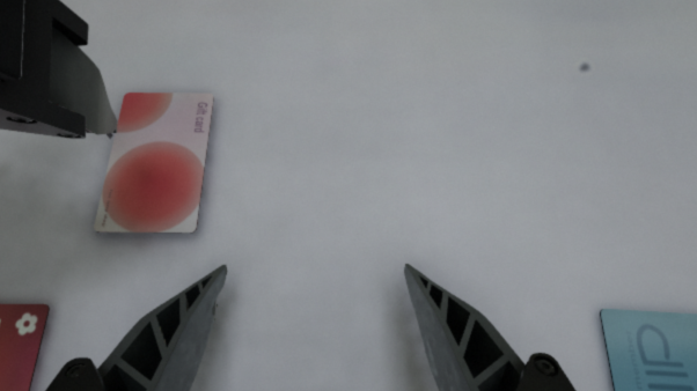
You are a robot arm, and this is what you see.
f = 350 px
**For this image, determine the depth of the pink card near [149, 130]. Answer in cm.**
19.5cm

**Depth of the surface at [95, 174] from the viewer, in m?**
0.189m

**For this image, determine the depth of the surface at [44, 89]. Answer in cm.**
8.7cm

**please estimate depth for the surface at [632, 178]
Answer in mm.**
209mm

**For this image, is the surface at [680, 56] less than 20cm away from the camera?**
no

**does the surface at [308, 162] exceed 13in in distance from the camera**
no

